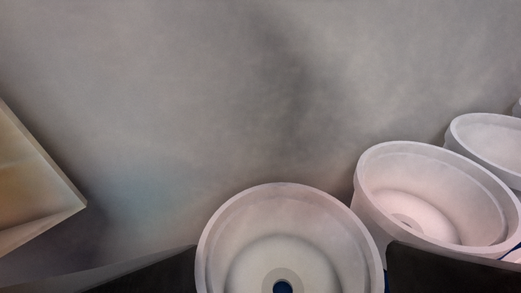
Query: The gripper should point straight at the surface at (x=433, y=149). How far must it move in each in-plane direction?
Result: Right 2.5 inches; up 1.2 inches.
Query: Must the jaws be moved left so they line up with the surface at (x=341, y=209)?
Result: Nope.
Query: The surface at (x=433, y=149): still ahead of the fingertips after they advance 0.6 inches in the direction they face?
Result: Yep.
Query: How much more must the gripper move forward for its fingers to be level with the surface at (x=341, y=209)?
Result: ~0.3 inches.
Query: How far to the left or right of where the gripper is pointing is the surface at (x=322, y=277)?
Result: Right 0.5 inches.
Query: remaining fingertip advance to the surface at (x=322, y=277)?
Result: ~0.5 inches.
Query: Up or down relative to the camera picture to get the arm pointing at the surface at (x=341, y=209)?
Result: Up.
